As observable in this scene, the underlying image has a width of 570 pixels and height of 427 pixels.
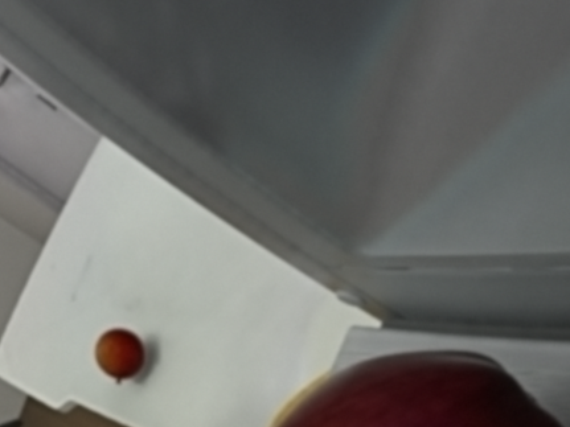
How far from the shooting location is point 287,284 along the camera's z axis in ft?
2.587

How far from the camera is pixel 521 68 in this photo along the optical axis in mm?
206

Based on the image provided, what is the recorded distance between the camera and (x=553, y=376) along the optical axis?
7.63 inches

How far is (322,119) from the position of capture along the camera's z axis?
21.2cm

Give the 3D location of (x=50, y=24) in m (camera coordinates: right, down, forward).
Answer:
(-0.060, -0.045, 0.161)

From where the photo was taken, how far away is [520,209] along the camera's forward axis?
178mm

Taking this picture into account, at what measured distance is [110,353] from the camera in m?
0.875

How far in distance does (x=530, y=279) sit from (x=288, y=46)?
10.0cm

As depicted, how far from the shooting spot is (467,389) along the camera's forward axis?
125 millimetres

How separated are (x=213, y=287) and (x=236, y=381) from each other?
0.538ft

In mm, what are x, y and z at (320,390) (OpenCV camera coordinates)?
(7, 38, 144)

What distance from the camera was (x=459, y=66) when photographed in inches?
9.08

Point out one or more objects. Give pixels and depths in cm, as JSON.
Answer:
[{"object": "orange-red fruit", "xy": [117, 357], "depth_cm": 87.4}]
